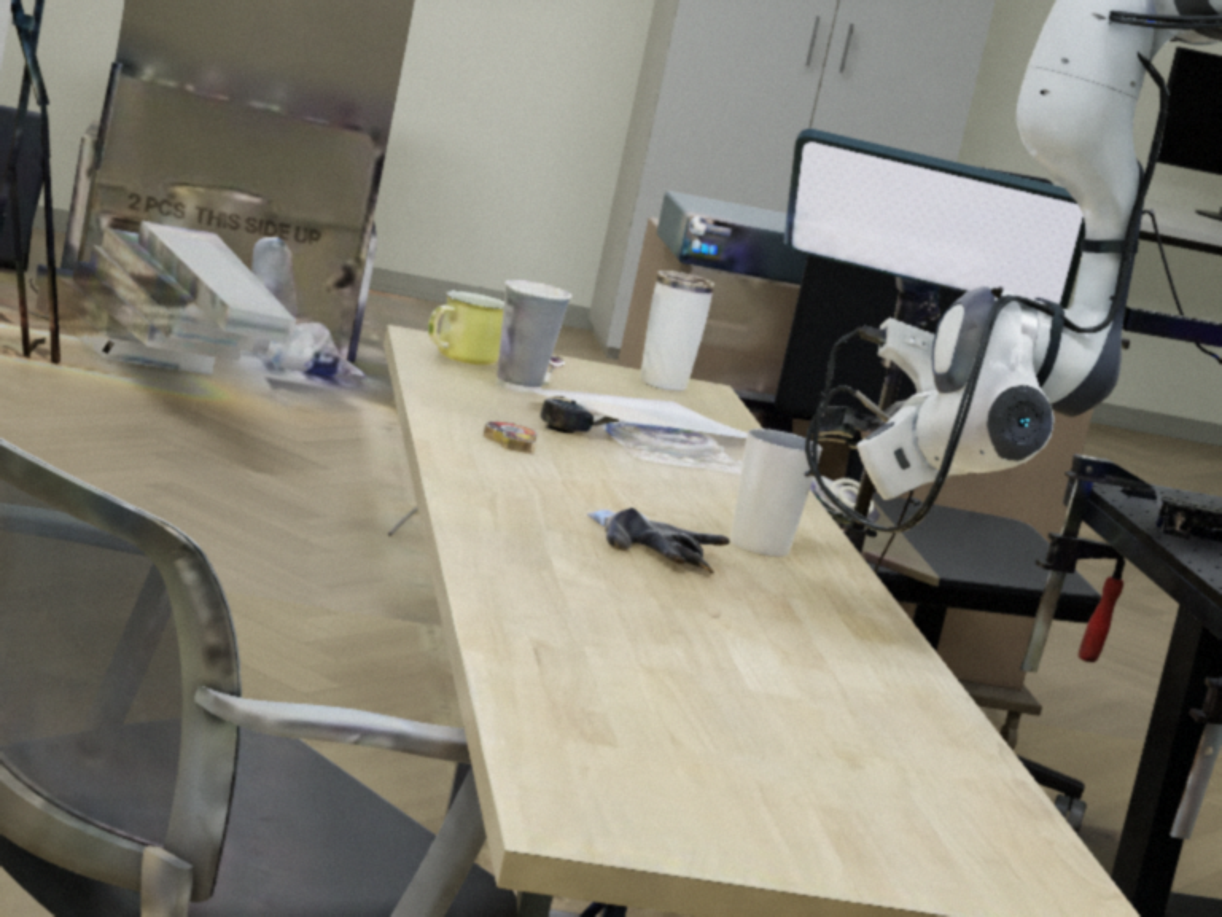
Q: What's the overall length of the grey cup at (x=537, y=314) (m)?
A: 0.15
Q: Would you mind estimating how wide the grey cup at (x=537, y=314) is (m)?
A: 0.07
Q: I need the width of the white tumbler at (x=673, y=357). [m]
A: 0.08
Q: longest dimension the white tumbler at (x=673, y=357)
[m]
A: 0.15
Q: Along the viewing direction, how far away is the grey cup at (x=537, y=314) (m)?
A: 3.41
